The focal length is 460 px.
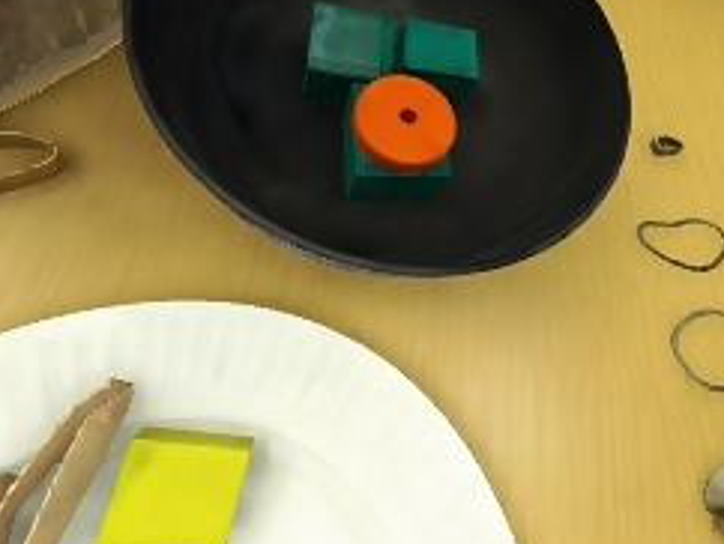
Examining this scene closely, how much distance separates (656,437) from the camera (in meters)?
0.199

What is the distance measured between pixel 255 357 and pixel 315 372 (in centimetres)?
1.9

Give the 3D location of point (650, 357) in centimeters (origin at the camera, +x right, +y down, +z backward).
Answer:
(13.3, 3.5, -20.6)

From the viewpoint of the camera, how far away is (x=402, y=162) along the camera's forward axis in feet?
0.513

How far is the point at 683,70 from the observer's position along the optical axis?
0.250 meters

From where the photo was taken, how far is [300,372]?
16.7cm

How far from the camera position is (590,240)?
0.698 ft

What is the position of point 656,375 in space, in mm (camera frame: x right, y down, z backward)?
(134, 43, -205)

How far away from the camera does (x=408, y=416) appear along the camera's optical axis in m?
0.168

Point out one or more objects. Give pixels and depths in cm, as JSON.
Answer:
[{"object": "orange ring block", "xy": [399, 112], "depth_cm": 16.0}, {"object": "yellow block", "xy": [175, 503], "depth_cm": 15.8}, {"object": "teal block", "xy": [345, 55], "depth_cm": 17.3}]

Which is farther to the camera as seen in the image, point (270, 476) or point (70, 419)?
point (270, 476)

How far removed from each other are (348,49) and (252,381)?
0.123 metres

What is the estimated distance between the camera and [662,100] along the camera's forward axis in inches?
9.47

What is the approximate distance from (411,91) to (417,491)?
0.438ft

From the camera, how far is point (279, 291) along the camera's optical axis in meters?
0.188

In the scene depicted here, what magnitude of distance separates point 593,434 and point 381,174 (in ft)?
0.445
